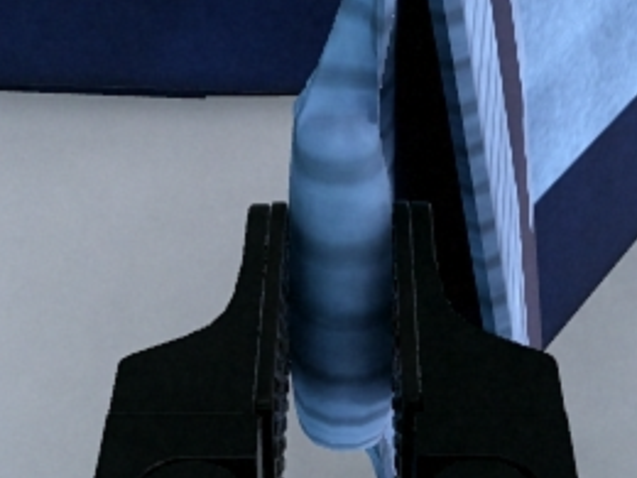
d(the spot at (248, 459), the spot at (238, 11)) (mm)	285
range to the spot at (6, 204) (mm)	456
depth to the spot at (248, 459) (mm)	135
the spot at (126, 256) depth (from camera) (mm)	463
